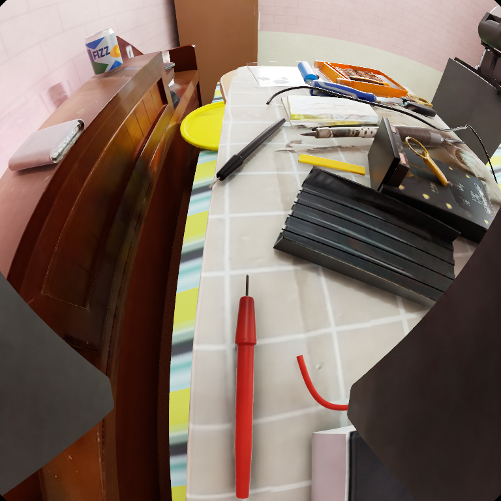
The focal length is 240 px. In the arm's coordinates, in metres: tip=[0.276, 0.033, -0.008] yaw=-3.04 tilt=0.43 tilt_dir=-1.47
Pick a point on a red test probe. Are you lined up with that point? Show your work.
Red test probe: at (244, 434)
Spot straight below the gripper: (234, 397)
Offset right in the image ≈ 0.005 m
Offset up in the image ≈ -0.017 m
Image right, in the arm's axes = (cos(yaw), sin(yaw)) = (cos(-3.04), sin(-3.04)) = (-0.995, -0.101)
Image up, in the arm's axes = (-sin(yaw), cos(yaw)) = (0.101, -0.995)
Move = offset right × image right + offset up × image up = 0.005 × (-0.995, -0.101) + (-0.017) × (0.101, -0.995) = (-0.007, 0.016) m
Target = tip + move = (0.276, 0.033) + (-0.007, 0.016) = (0.269, 0.049) m
Length of the move = √((-0.007)² + 0.016²) = 0.017 m
Lined up (within 0.02 m)? 0.017 < 0.02, so yes
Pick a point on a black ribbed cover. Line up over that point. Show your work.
Black ribbed cover: at (331, 238)
Spot straight below the gripper: (234, 397)
Offset right in the image ≈ 0.056 m
Offset up in the image ≈ 0.085 m
Image right, in the arm's axes = (cos(yaw), sin(yaw)) = (cos(-3.04), sin(-3.04)) = (-0.995, -0.101)
Image up, in the arm's axes = (-sin(yaw), cos(yaw)) = (0.101, -0.995)
Move = offset right × image right + offset up × image up = 0.056 × (-0.995, -0.101) + 0.085 × (0.101, -0.995) = (-0.047, -0.090) m
Target = tip + move = (0.276, 0.033) + (-0.047, -0.090) = (0.229, -0.057) m
Length of the move = √((-0.047)² + (-0.090)²) = 0.102 m
Lined up before the move (within 0.02 m)? 0.102 ≥ 0.02, so no
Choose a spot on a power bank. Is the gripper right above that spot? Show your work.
Power bank: at (43, 145)
Spot straight below the gripper: (234, 397)
Offset right in the image ≈ -0.210 m
Offset up in the image ≈ 0.189 m
Image right, in the arm's axes = (cos(yaw), sin(yaw)) = (cos(-3.04), sin(-3.04)) = (-0.995, -0.101)
Image up, in the arm's axes = (-sin(yaw), cos(yaw)) = (0.101, -0.995)
Move = offset right × image right + offset up × image up = -0.210 × (-0.995, -0.101) + 0.189 × (0.101, -0.995) = (0.228, -0.167) m
Target = tip + move = (0.276, 0.033) + (0.228, -0.167) = (0.504, -0.134) m
Length of the move = √(0.228² + (-0.167)²) = 0.283 m
Lined up (within 0.02 m)? 0.283 ≥ 0.02, so no
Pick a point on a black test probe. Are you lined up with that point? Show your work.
Black test probe: at (240, 156)
Spot straight below the gripper: (234, 397)
Offset right in the image ≈ 0.000 m
Offset up in the image ≈ 0.151 m
Image right, in the arm's axes = (cos(yaw), sin(yaw)) = (cos(-3.04), sin(-3.04)) = (-0.995, -0.101)
Image up, in the arm's axes = (-sin(yaw), cos(yaw)) = (0.101, -0.995)
Move = offset right × image right + offset up × image up = 0.000 × (-0.995, -0.101) + 0.151 × (0.101, -0.995) = (0.015, -0.150) m
Target = tip + move = (0.276, 0.033) + (0.015, -0.150) = (0.291, -0.117) m
Length of the move = √(0.015² + (-0.150)²) = 0.151 m
Lined up (within 0.02 m)? 0.151 ≥ 0.02, so no
